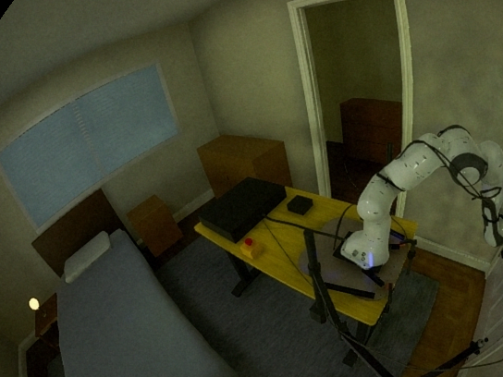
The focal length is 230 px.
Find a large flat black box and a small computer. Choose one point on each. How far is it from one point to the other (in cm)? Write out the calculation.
Large flat black box: pixel (239, 202), depth ~ 142.7 cm
Small computer: pixel (306, 204), depth ~ 134.6 cm
Gap across the image ~ 40.8 cm
Depth gap = 142.7 - 134.6 = 8.1 cm
Total distance = sqrt(gap across the image**2 + depth gap**2) = sqrt(40.8**2 + 8.1**2) = 41.6 cm
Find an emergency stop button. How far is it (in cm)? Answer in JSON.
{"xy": [252, 251], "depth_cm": 113.0}
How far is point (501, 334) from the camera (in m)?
0.698
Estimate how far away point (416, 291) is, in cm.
156.4
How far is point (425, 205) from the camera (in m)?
1.644
